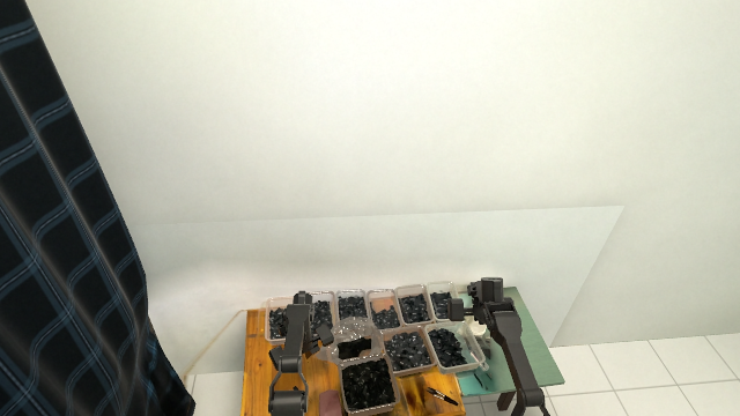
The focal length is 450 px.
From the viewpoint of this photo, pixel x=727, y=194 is 1.56 metres away.
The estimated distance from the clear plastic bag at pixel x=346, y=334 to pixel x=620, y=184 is 1.03 metres.
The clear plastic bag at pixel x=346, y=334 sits 1.49 metres from the camera.
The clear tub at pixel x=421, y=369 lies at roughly 1.44 metres from the camera.
